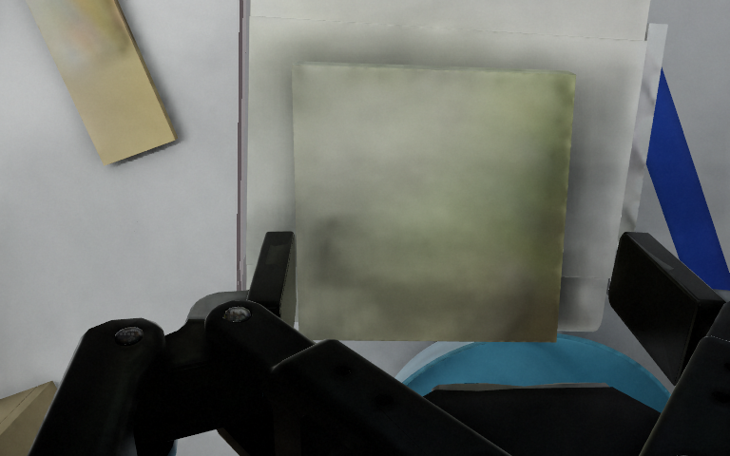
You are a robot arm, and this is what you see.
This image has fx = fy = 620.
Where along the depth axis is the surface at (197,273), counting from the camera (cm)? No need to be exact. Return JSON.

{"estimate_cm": 33}

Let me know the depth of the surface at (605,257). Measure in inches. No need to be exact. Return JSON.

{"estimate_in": 8}

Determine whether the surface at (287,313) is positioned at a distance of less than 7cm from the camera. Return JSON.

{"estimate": false}

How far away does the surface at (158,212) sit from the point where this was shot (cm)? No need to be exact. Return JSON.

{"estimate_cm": 32}

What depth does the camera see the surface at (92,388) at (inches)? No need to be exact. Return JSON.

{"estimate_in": 4}

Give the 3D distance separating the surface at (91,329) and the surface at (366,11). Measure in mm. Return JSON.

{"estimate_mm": 113}

